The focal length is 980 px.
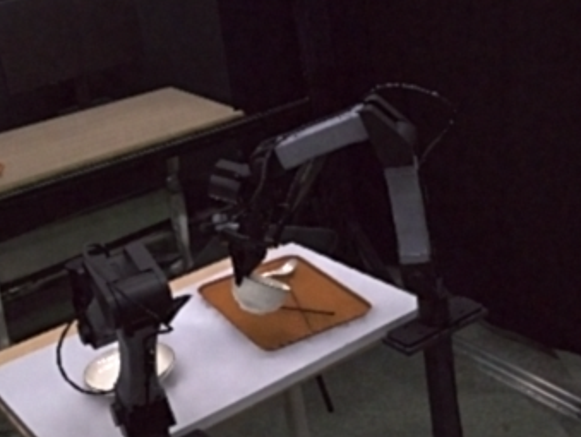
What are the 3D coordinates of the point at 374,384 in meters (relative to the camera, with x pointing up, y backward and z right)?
(-0.494, -2.938, 0.250)

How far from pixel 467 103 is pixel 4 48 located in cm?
164.5

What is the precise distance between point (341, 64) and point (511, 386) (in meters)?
1.202

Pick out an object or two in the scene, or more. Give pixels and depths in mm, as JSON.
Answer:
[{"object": "white ceramic bowl", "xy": [259, 299], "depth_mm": 1905}]

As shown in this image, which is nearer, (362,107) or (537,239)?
(362,107)

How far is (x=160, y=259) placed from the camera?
68.56 inches

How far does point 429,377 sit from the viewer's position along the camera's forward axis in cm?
197.4

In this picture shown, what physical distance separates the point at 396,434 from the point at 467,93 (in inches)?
38.42

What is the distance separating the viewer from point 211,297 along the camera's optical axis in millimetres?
2207

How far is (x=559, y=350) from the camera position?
2.811m

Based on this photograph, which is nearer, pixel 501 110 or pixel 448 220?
pixel 501 110

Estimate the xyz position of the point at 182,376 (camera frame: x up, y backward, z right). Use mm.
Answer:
(-305, -1912, -209)

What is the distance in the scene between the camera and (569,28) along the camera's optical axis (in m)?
2.481

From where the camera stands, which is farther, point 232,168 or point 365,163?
point 365,163

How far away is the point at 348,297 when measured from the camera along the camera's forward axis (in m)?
2.109

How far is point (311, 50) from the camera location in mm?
3139

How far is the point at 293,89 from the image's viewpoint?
3.336 metres

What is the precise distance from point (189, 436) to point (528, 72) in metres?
1.441
